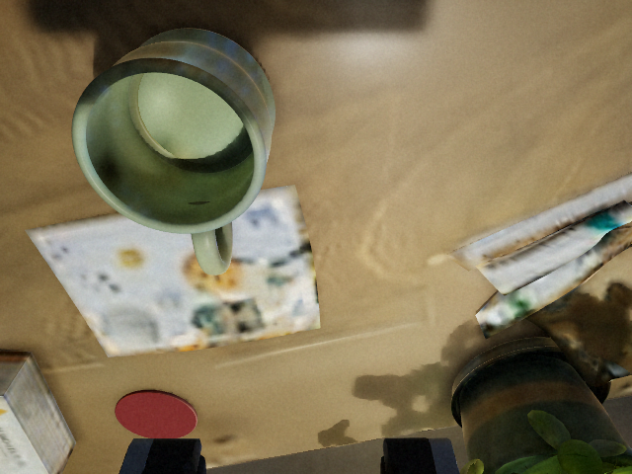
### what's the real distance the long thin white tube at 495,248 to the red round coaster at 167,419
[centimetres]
approx 39 cm

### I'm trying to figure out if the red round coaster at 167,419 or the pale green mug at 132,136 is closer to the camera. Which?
It looks like the pale green mug is nearer.

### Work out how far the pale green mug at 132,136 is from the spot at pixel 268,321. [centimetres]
Around 21 cm.

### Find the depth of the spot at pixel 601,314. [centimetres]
41 cm, roughly.

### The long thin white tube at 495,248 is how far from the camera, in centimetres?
38 cm, roughly.

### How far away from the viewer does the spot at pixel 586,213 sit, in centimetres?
That's 36 cm.

